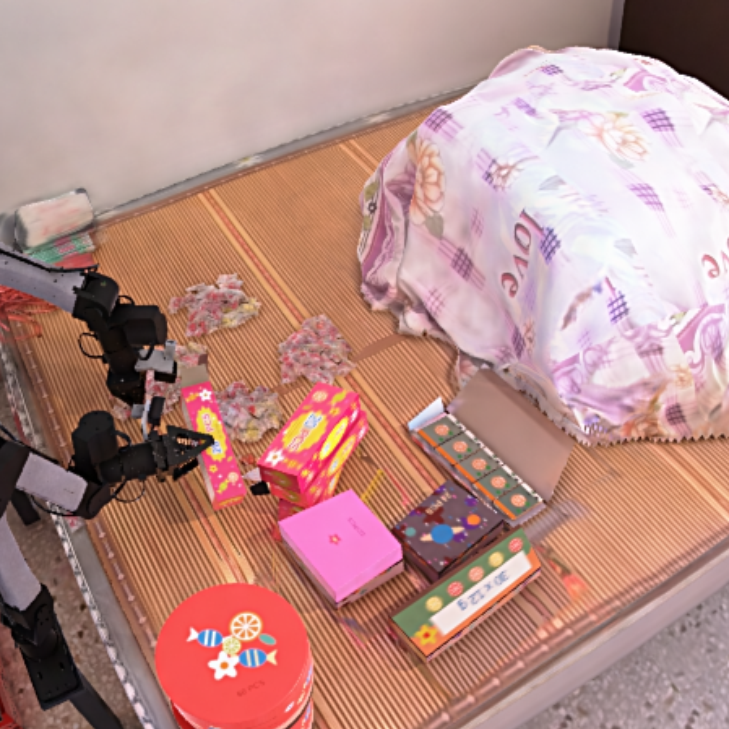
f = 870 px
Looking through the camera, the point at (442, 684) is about 124 cm away.
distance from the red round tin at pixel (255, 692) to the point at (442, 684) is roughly 36 cm
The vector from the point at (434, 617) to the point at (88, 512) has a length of 55 cm.
